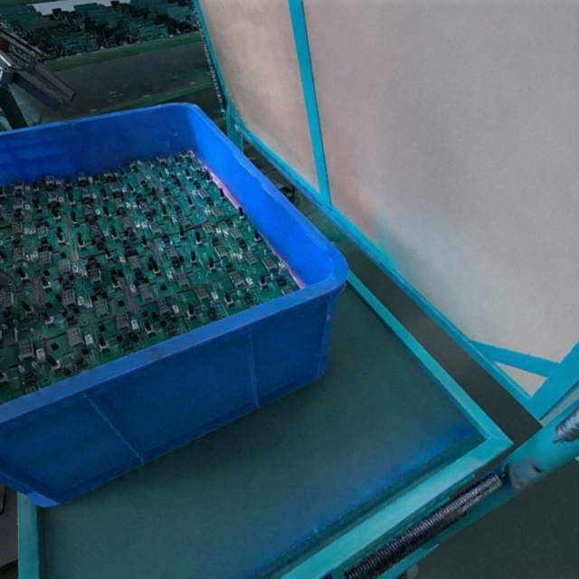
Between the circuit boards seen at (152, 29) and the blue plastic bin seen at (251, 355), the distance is 1008 mm.
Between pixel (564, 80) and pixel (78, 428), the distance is 465 mm.
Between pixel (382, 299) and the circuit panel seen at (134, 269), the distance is 1083 mm.
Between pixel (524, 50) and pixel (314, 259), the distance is 275 mm.
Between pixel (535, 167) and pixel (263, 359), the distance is 319 mm.
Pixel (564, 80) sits 208 mm from the camera.
